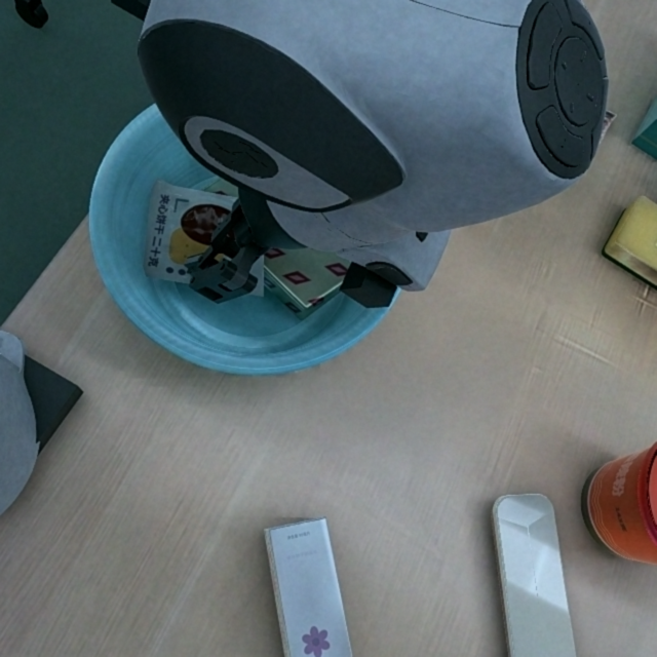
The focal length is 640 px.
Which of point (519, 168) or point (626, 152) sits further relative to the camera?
point (626, 152)

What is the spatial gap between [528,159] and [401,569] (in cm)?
37.6

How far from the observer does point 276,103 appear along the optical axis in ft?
0.714

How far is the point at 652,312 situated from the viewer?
2.031 feet

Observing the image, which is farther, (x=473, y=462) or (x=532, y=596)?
(x=473, y=462)

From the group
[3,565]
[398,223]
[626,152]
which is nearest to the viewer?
[398,223]

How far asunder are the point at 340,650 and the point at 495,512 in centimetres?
16.3

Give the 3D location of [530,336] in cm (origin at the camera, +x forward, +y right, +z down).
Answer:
(59.0, 18.6, 0.7)

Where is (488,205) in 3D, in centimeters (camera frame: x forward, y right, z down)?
(26.1, 6.5, -5.0)

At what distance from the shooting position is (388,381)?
0.555 m

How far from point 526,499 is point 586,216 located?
297mm

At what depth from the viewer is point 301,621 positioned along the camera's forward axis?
16.99 inches

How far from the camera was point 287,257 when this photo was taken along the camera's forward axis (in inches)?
21.30

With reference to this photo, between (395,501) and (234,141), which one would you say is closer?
(234,141)

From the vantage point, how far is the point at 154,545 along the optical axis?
485 mm

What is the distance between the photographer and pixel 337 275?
0.543 m

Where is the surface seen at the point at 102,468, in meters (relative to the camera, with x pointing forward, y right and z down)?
(0.495, -0.175, 0.108)

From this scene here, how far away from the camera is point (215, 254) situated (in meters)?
0.455

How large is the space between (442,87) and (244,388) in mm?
356

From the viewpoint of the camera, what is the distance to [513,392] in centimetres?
57.0

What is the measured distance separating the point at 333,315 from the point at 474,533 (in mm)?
216

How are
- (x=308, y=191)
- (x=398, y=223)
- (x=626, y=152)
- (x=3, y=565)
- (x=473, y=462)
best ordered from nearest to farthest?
(x=308, y=191) < (x=398, y=223) < (x=3, y=565) < (x=473, y=462) < (x=626, y=152)

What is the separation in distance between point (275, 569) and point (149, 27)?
349 millimetres
